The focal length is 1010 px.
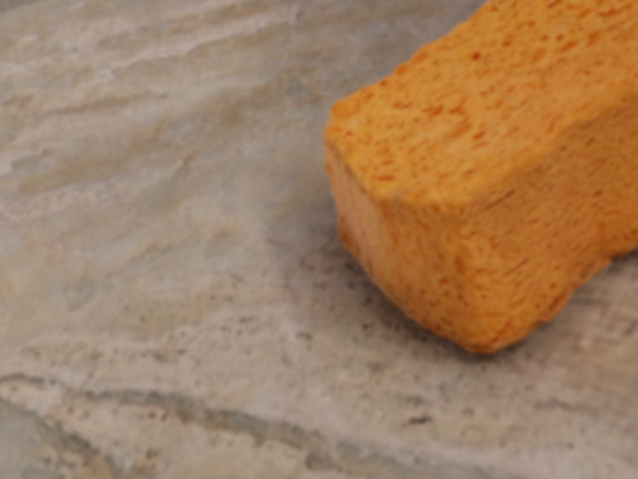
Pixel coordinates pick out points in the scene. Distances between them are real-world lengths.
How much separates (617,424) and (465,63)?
0.253ft

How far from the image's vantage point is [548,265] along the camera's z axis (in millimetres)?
186

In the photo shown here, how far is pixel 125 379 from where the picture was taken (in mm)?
204

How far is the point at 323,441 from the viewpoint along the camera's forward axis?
18.1 cm

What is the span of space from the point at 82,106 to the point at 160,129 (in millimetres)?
37

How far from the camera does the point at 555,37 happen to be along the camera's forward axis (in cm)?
21.0

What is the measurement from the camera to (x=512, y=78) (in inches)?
7.97

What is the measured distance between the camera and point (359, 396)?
187 millimetres

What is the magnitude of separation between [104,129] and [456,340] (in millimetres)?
140

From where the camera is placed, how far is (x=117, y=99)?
30.0cm

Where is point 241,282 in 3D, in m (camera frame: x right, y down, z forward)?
(-0.017, 0.009, 0.219)

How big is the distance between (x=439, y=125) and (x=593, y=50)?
0.036m

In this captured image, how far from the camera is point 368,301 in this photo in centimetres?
20.6

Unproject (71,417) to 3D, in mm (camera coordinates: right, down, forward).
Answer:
(-49, 35, 199)

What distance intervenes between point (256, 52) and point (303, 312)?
0.389ft

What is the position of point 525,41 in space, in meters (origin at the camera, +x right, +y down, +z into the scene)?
(0.042, -0.041, 0.211)

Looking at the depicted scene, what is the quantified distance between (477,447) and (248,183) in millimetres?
98

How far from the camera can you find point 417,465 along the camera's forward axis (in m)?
0.173
